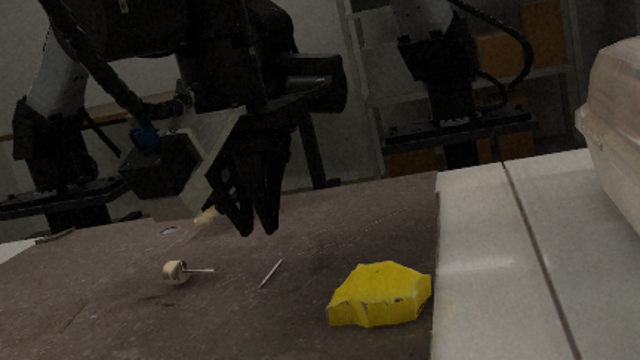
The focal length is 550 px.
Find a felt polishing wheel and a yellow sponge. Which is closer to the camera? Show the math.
Felt polishing wheel: at (172, 268), depth ≈ 46.4 cm
Yellow sponge: at (390, 286), depth ≈ 35.0 cm
Comparison: 35.0 < 46.4
Answer: yellow sponge
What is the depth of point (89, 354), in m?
0.388
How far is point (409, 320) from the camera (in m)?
0.346
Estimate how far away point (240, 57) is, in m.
0.389
